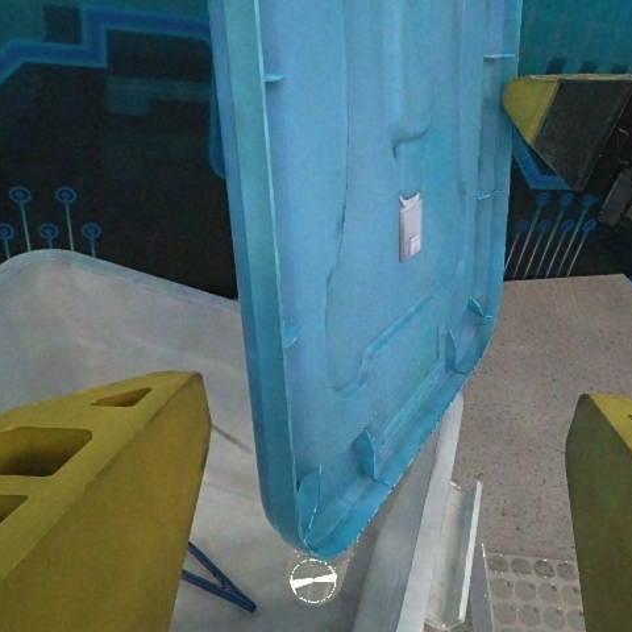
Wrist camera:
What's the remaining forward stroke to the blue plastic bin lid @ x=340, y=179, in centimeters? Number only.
12.9
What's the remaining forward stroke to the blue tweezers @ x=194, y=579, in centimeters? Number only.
18.6
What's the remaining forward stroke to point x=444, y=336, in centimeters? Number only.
20.4
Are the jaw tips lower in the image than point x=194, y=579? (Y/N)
N
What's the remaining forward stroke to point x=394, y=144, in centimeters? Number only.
17.7
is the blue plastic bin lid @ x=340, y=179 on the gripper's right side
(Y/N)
N
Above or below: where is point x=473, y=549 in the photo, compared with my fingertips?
below
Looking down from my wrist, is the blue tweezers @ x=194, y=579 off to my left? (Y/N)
Y
